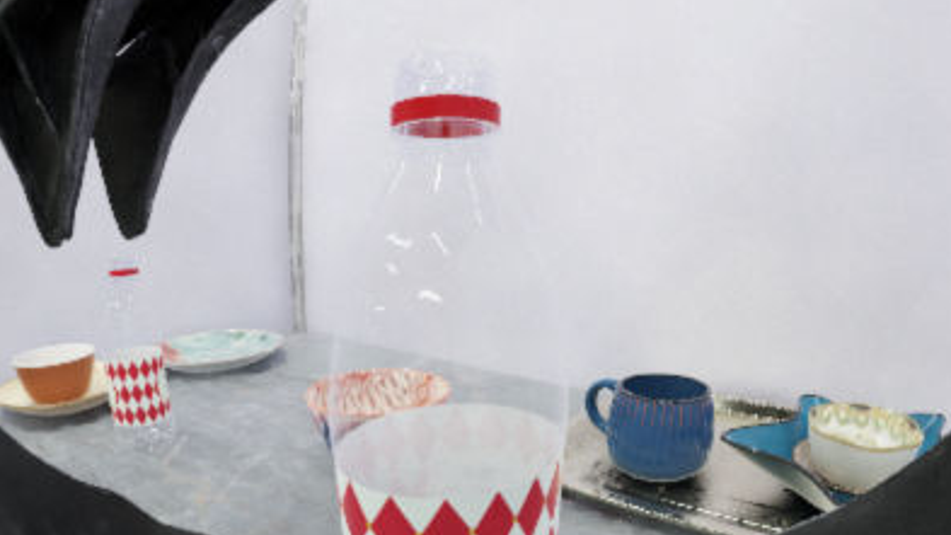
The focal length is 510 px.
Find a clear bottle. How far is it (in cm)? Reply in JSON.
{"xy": [458, 412], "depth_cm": 10.2}
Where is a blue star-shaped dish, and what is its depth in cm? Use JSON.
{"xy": [765, 441], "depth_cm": 32.5}
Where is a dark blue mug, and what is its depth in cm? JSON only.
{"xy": [676, 434], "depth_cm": 32.0}
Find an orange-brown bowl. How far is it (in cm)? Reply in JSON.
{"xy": [49, 381], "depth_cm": 41.5}
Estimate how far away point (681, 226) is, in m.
0.503
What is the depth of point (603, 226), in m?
0.560
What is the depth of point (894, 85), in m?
0.336
